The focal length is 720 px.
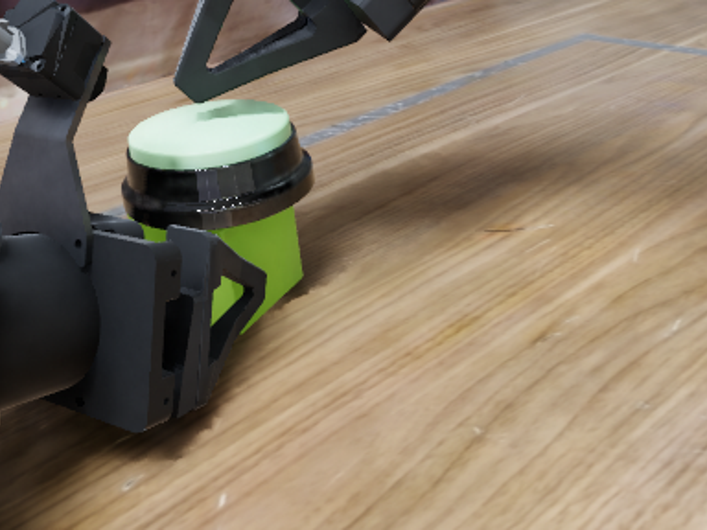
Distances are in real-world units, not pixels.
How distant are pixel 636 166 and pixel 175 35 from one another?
0.46m

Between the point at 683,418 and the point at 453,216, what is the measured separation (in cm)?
18.2

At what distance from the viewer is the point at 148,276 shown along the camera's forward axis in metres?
0.23

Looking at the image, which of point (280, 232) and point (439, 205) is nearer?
point (280, 232)

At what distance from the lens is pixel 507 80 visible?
628 millimetres

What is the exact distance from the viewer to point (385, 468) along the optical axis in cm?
25.0

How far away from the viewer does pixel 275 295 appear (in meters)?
0.34

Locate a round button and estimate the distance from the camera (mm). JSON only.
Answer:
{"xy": [225, 184], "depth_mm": 292}

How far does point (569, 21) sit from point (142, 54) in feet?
1.50

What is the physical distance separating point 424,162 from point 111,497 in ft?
1.01

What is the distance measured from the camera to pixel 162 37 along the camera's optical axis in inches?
27.40

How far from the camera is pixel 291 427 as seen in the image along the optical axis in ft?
0.89

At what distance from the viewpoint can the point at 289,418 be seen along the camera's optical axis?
27.4cm

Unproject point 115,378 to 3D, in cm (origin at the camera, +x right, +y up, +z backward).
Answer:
(-8.1, -3.8, -24.1)

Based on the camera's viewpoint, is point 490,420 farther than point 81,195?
Yes

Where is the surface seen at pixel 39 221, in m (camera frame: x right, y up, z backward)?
(-0.108, 0.015, -0.244)

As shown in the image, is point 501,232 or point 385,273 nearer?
point 385,273

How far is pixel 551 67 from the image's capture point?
0.65 m
